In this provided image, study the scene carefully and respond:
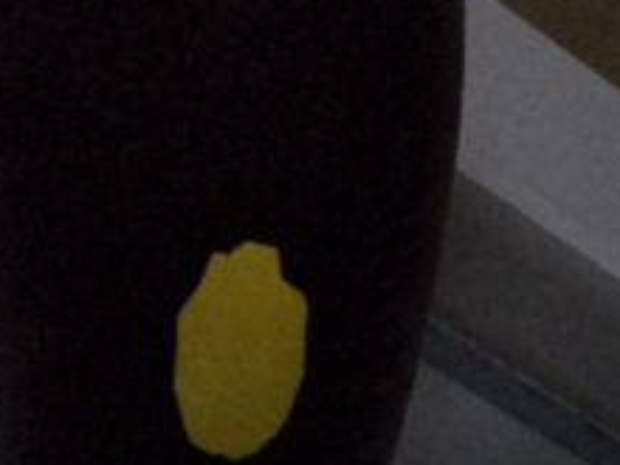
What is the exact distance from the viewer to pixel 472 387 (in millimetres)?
118

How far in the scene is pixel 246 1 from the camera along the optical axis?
0.243 ft

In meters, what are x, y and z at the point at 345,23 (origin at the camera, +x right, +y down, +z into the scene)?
(0.001, -0.008, 0.076)

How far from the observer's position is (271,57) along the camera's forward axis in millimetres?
75

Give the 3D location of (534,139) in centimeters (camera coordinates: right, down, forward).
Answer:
(1.3, -0.5, 11.8)

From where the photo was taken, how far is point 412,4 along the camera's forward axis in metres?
0.078

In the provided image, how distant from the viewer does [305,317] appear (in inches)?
3.29

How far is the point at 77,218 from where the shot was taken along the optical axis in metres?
0.080

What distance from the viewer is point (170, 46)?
2.93 inches

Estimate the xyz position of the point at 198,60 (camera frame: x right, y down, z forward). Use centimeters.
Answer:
(-0.4, -0.7, 7.5)

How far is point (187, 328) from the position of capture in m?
0.082

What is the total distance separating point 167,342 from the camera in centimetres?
8.3
